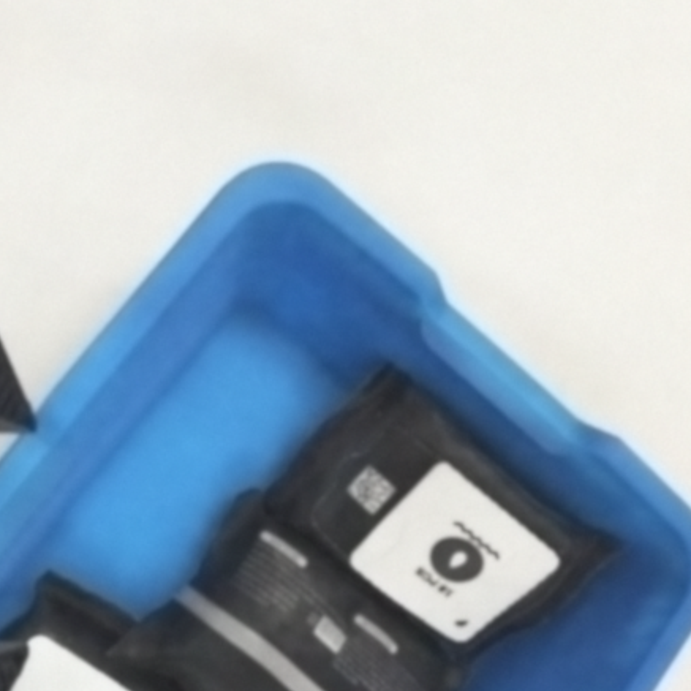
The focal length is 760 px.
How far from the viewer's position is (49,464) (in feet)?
0.771

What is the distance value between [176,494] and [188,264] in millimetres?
108

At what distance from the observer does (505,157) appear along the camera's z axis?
384 mm

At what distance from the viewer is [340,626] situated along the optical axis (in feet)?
0.951

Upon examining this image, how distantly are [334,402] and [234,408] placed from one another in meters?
0.045

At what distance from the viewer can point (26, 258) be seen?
1.014ft

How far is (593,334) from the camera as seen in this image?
38.5cm

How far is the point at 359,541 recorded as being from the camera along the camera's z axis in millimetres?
296

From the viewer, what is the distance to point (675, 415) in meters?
0.393

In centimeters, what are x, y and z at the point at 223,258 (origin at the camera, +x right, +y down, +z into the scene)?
(-4.3, -2.7, 26.7)

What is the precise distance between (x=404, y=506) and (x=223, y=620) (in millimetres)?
84

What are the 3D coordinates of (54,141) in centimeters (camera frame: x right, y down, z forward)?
(-12.0, -7.9, 32.1)

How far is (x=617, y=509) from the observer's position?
303mm

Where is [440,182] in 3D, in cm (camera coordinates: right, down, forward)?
(4.0, -6.8, 37.2)

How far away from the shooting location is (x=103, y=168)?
32.5 centimetres
